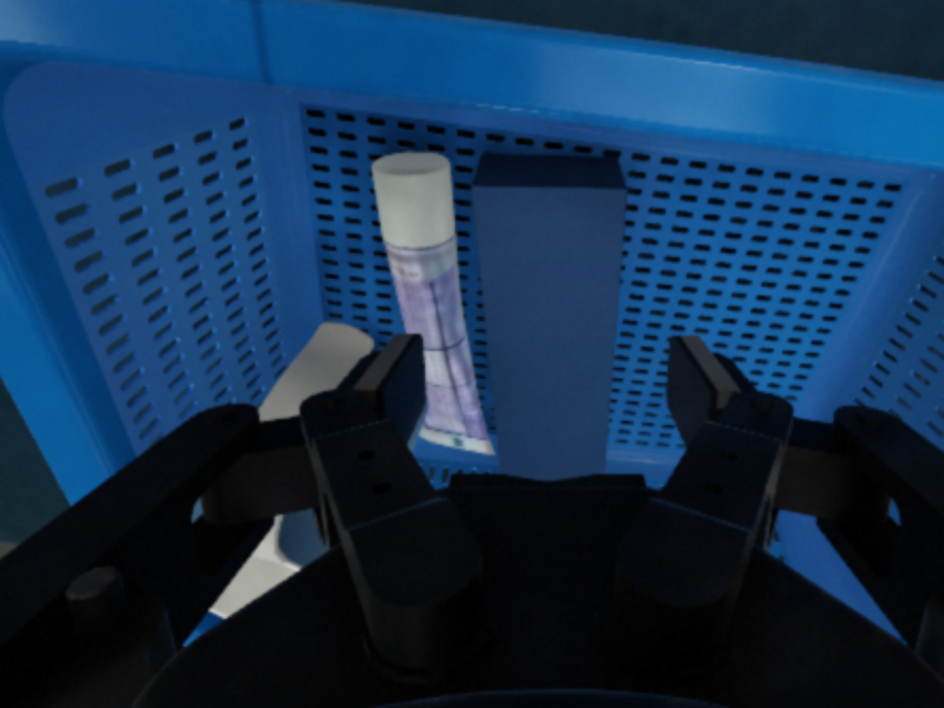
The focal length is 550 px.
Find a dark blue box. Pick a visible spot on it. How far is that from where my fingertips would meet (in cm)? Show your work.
Where the fingertips would meet: at (546, 367), depth ≈ 15.4 cm
Dark blue box: at (547, 298), depth ≈ 21.6 cm
Forward = object depth − fingertip depth = 21.6 − 15.4 = 6.2 cm
Right of the fingertips ≈ 0.0 cm
Down from the fingertips ≈ -1.8 cm
Total distance = √(forward² + right² + down²) = √(6.2² + 0.0² + (-1.8)²) = 6.5 cm
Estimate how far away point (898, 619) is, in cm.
8.6
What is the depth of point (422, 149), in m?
0.222
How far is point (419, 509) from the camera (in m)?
0.066
